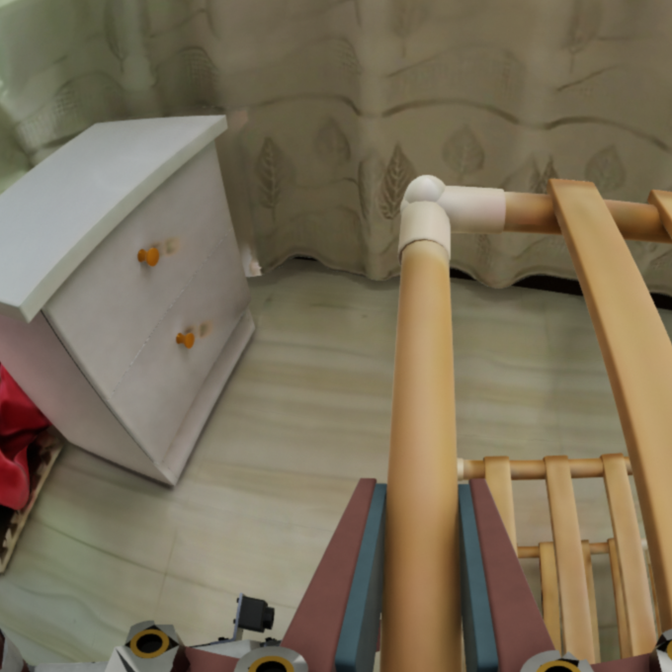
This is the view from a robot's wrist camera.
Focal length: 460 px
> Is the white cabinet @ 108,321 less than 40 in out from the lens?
yep
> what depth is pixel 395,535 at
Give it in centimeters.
9.4 cm
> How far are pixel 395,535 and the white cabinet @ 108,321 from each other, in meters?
0.515 m
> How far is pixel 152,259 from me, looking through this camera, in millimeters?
543 mm
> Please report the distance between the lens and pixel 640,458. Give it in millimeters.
86 mm
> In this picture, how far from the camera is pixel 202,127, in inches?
23.6 in
